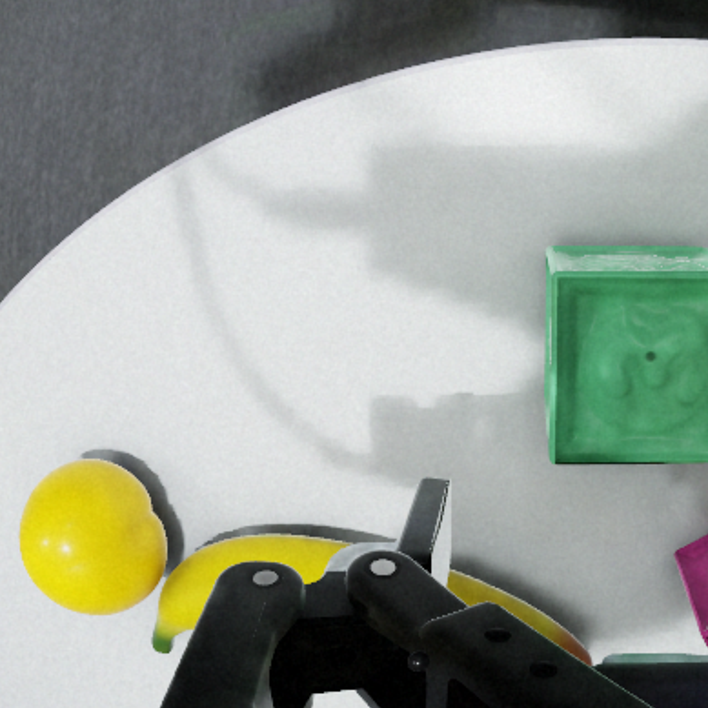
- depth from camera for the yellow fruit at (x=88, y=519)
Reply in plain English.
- Looks like 244 mm.
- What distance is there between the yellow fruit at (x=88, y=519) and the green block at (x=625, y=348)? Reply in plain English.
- 189 mm
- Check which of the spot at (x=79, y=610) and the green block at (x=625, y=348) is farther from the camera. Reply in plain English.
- The spot at (x=79, y=610) sits farther back.
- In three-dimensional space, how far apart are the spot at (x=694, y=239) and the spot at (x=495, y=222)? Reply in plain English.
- Roughly 66 mm.
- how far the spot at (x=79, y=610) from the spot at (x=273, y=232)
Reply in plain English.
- 157 mm or so.
